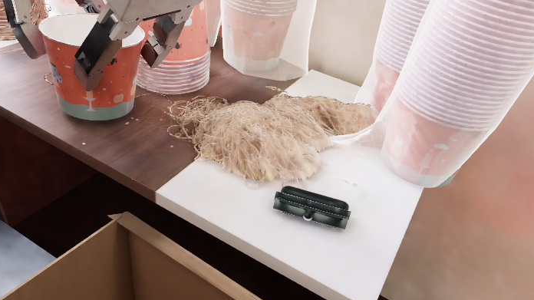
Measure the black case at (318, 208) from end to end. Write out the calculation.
Real size ≈ 11.1 cm
Edge pixels: (274, 196), (349, 217)
Size in pixels = √((349 - 274)² + (217 - 196)²) = 78 px
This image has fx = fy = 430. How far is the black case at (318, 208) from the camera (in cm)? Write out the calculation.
Distance from the camera = focal length · real size / size in pixels = 430 · 11.1 / 78 = 61.2 cm
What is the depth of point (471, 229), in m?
1.02
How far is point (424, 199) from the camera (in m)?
1.05
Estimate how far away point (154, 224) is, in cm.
141.4
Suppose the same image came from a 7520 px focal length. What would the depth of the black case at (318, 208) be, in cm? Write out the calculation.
Distance from the camera = focal length · real size / size in pixels = 7520 · 11.1 / 78 = 1070.2 cm
